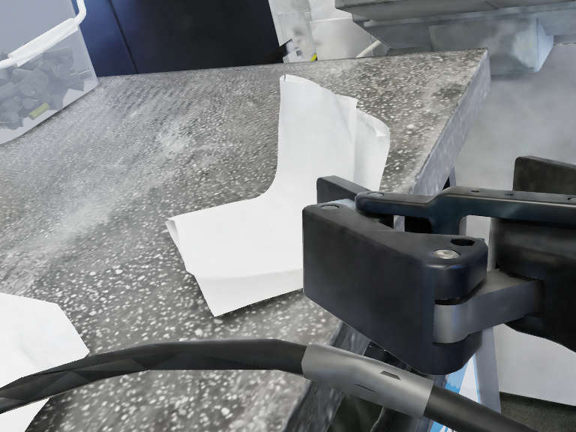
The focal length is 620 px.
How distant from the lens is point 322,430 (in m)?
0.26

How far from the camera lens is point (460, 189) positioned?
17.6cm

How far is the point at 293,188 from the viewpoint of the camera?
34.5 cm

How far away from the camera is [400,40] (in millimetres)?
782

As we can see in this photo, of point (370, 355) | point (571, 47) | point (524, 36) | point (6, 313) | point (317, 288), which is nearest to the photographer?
point (317, 288)

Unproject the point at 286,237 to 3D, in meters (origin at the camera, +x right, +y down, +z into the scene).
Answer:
(-0.001, 0.011, 0.313)

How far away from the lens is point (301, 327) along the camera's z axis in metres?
0.28

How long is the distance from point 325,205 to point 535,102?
74.9cm

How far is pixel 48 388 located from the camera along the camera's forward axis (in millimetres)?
137

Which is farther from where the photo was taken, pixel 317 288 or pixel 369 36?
pixel 369 36

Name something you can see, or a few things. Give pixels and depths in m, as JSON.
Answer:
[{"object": "bent white paper", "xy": [219, 250], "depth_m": 0.295}]

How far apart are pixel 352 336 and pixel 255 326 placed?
0.147 ft

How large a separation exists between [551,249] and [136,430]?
0.586 ft

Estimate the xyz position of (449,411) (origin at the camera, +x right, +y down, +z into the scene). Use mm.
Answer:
(26, 32, 100)

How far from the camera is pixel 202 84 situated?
23.29 inches

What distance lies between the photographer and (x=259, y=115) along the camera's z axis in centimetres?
49.1

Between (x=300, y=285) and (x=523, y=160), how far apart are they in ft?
0.38

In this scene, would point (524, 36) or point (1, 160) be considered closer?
point (1, 160)
